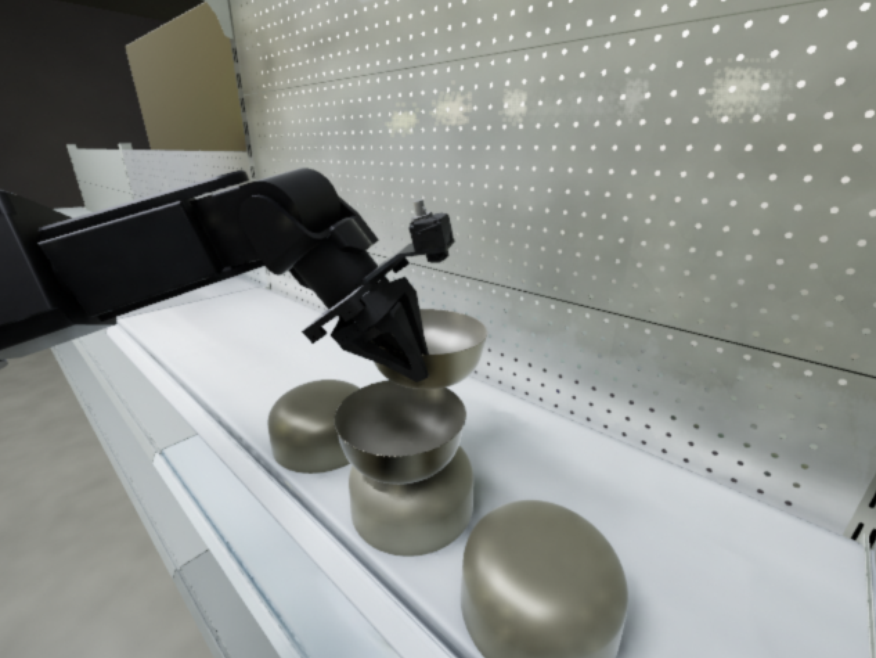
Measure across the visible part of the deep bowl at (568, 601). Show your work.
Real size ≈ 12.1 cm
Opposite edges: (461, 597), (627, 597)
Size in the image = 627 − 461 = 166 px
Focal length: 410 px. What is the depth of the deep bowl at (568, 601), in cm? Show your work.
Depth = focal length × real size / size in the image = 410 × 12.1 / 166 = 29.9 cm
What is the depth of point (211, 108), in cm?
130.3
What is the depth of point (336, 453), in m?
0.473
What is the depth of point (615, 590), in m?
0.293
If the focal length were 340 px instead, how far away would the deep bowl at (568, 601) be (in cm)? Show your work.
Depth = focal length × real size / size in the image = 340 × 12.1 / 166 = 24.8 cm
